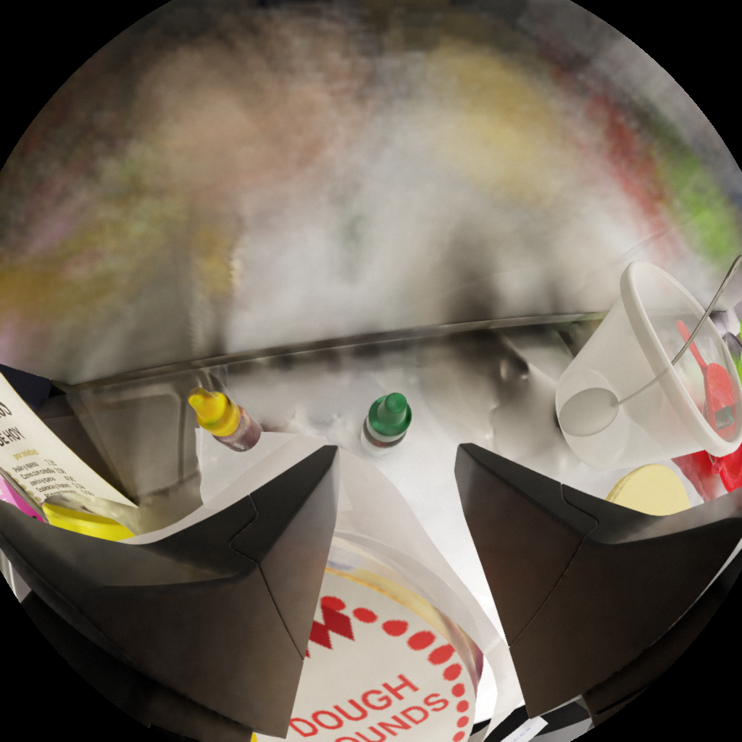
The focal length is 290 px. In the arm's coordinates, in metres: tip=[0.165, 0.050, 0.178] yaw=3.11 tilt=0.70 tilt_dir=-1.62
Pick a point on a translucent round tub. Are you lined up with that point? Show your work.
Translucent round tub: pixel (661, 405)
Going straight down, the gripper lands at: (381, 484)
Offset right in the image ≈ 0.124 m
Offset up in the image ≈ 0.012 m
Image right, in the arm's axes = (cos(yaw), sin(yaw)) = (cos(3.11), sin(3.11)) = (-1.000, 0.032)
Image up, in the arm's axes = (-sin(yaw), cos(yaw)) = (-0.032, -1.000)
Move = offset right * image right + offset up * image up = 0.124 * (-1.000, 0.032) + 0.012 * (-0.032, -1.000) = (-0.124, -0.008) m
Target = tip + move = (0.165, 0.050) + (-0.124, -0.008) = (0.041, 0.042) m
Distance to move = sqrt((-0.124)^2 + (-0.008)^2) = 0.124 m
Lined up (within 0.02 m)? 0.124 >= 0.02, so no
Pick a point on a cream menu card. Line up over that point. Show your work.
Cream menu card: pixel (61, 470)
Going straight down, the gripper lands at: (381, 484)
Offset right in the image ≈ -0.237 m
Offset up in the image ≈ -0.027 m, after correcting for the viewing angle (in raw pixels, the point is above the landing spot)
Image right, in the arm's axes = (cos(yaw), sin(yaw)) = (cos(3.11), sin(3.11)) = (-1.000, 0.032)
Image up, in the arm's axes = (-sin(yaw), cos(yaw)) = (-0.032, -1.000)
Move = offset right * image right + offset up * image up = -0.237 * (-1.000, 0.032) + (-0.027) * (-0.032, -1.000) = (0.238, 0.019) m
Target = tip + move = (0.165, 0.050) + (0.238, 0.019) = (0.403, 0.069) m
Distance to move = sqrt(0.238^2 + 0.019^2) = 0.239 m
Lined up before the move (within 0.02 m)? 0.239 >= 0.02, so no
